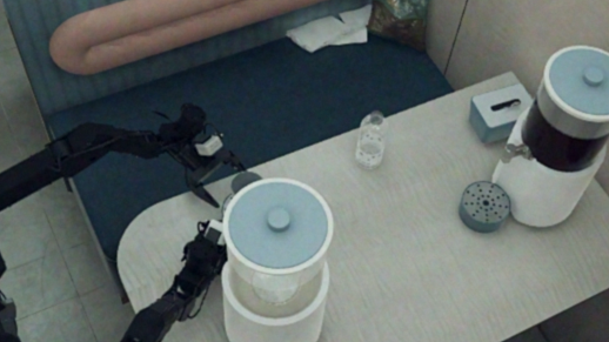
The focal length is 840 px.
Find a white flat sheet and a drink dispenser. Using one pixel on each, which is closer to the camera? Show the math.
White flat sheet: at (353, 25), depth ≈ 273.0 cm
Drink dispenser: at (282, 306), depth ≈ 154.6 cm
Comparison: 154.6 < 273.0
Closer: drink dispenser
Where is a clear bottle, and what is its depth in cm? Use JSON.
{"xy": [374, 151], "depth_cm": 200.4}
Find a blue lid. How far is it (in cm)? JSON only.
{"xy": [595, 81], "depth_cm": 169.0}
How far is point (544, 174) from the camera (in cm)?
184.3
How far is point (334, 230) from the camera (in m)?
1.97
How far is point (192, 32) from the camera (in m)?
2.40
